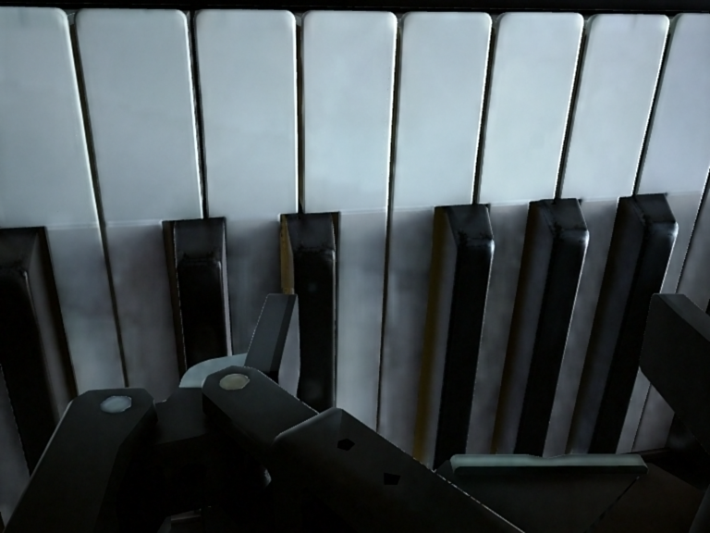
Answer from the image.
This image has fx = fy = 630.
Q: From this vantage point, how far off is the point at [436, 413]?
A: 18.7 centimeters.
Q: Can you tell how far the point at [490, 222] is from the camera?
A: 17.4 centimeters.
Q: Determine whether the point at [564, 180] is located at a distance greater than 40 centimeters from the camera. Answer yes or no.
A: No.
Q: Need depth of the point at [342, 97] from the camera.
A: 15.1 centimeters.
Q: Give the 3D distance separating the point at [564, 275] and the point at [342, 97].
A: 7.7 centimeters.
Q: Estimate depth: the point at [564, 275].
A: 17.3 centimeters.
Q: I'd like the distance from the camera to the point at [75, 282].
A: 15.7 centimeters.
Q: Please tell me the depth of the point at [222, 226] as seen from the camera.
A: 15.5 centimeters.
